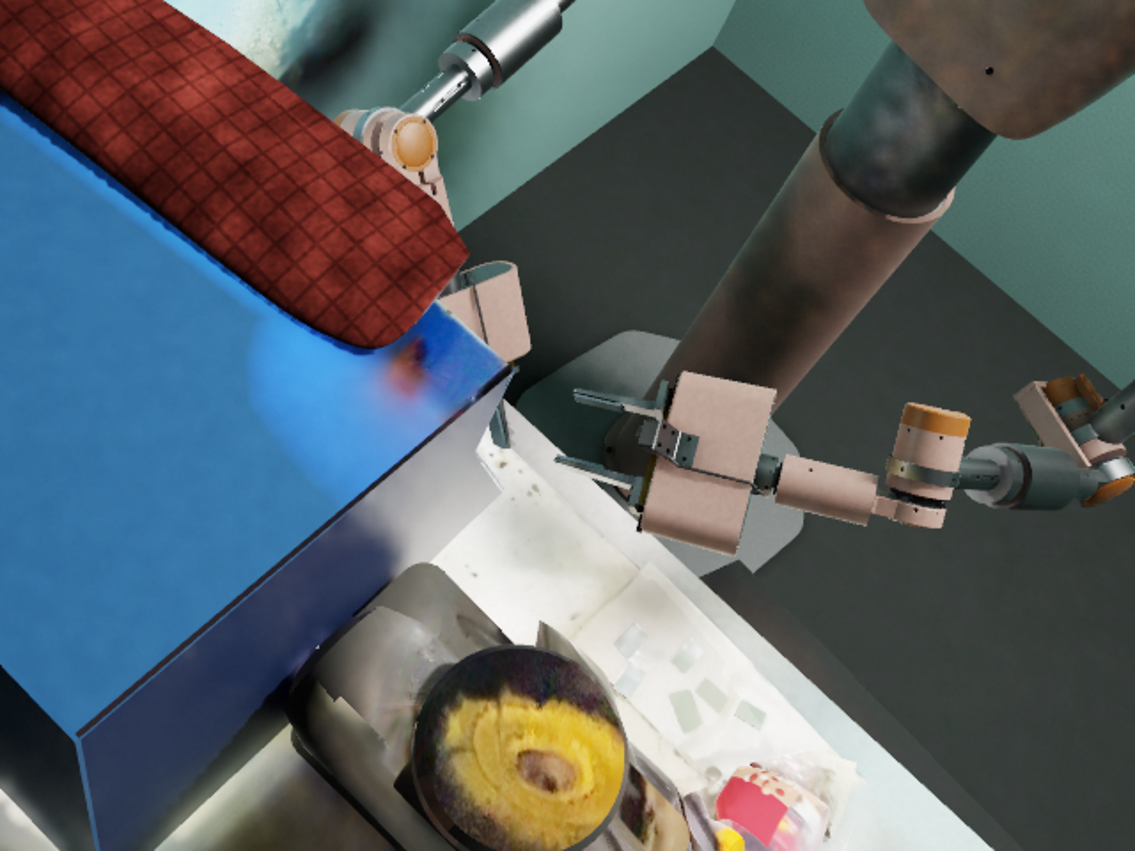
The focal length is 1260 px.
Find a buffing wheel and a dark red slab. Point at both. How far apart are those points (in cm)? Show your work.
Buffing wheel: at (488, 731), depth ~ 77.9 cm
Dark red slab: at (226, 156), depth ~ 72.0 cm
Difference in the image plane ~ 37.3 cm
Depth difference = 77.9 - 72.0 = 5.9 cm
Distance = sqrt(difference in the image plane**2 + depth difference**2) = sqrt(37.3**2 + 5.9**2) = 37.8 cm
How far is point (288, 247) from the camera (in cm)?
71.2
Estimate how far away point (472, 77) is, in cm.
112.2
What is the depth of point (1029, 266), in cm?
253.8
